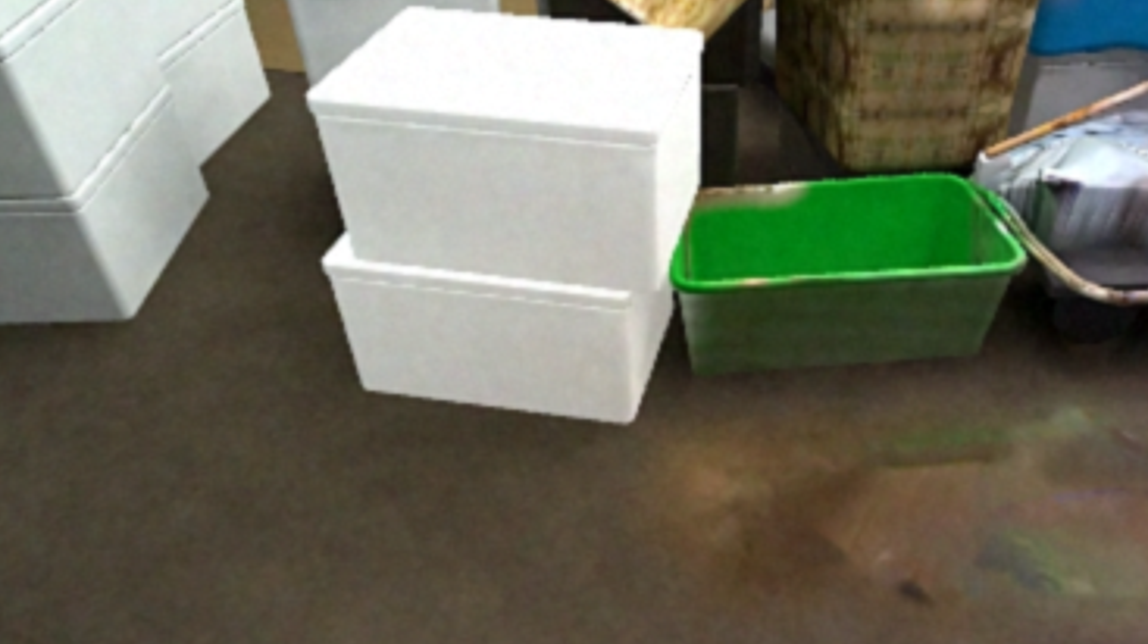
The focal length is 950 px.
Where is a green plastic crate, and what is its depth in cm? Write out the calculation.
Position in the image: (933, 279)
Opposite edges: (670, 284), (1025, 259)
Apparent span = sqrt((1025 - 670)**2 + (284 - 259)**2) = 356 px
Real span ~ 69.7 cm
Depth = focal length * real span / apparent span = 950 * 69.7 / 356 = 186.0 cm
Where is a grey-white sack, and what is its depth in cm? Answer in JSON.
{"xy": [1096, 207], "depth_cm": 184.6}
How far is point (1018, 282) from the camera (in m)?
2.226
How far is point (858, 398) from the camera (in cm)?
191.2
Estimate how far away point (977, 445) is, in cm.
181.7
